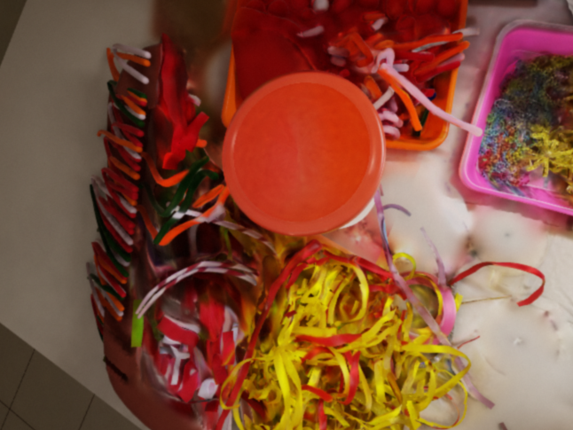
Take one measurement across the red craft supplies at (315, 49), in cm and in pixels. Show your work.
Physical span ≈ 25.1 cm
Edge pixels: (231, 38), (453, 69)
Span in pixels = √((453 - 231)² + (69 - 38)²) = 224 px
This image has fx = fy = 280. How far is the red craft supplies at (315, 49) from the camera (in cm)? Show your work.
Distance from the camera = focal length × physical span / span in pixels = 280 × 25.1 / 224 = 31.4 cm
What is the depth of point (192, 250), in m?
0.271
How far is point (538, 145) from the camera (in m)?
0.280
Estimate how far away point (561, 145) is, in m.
0.272
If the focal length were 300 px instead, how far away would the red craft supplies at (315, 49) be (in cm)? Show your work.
Distance from the camera = focal length × physical span / span in pixels = 300 × 25.1 / 224 = 33.6 cm
